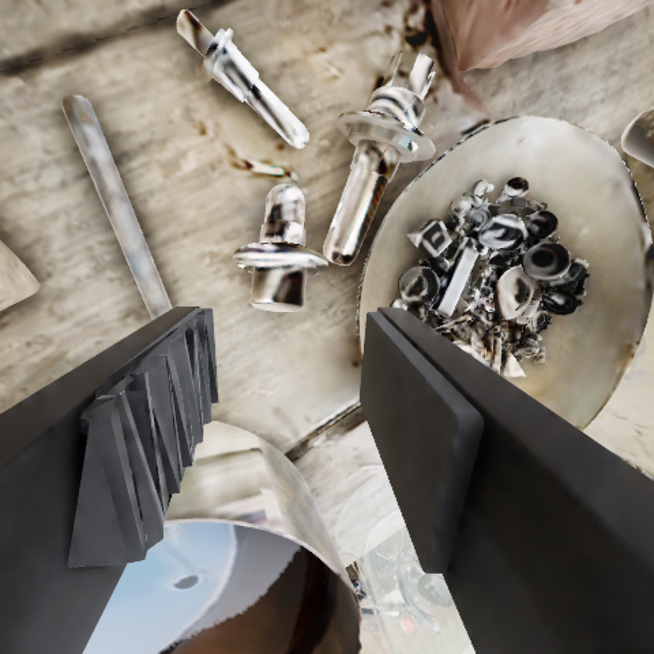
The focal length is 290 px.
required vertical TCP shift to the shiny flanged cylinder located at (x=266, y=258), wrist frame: up by 2.3 cm
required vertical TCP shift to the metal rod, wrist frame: up by 0.5 cm
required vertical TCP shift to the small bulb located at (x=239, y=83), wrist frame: up by 8.4 cm
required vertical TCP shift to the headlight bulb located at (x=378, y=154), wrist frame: up by 6.1 cm
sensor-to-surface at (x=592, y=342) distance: 20.0 cm
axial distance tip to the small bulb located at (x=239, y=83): 5.6 cm
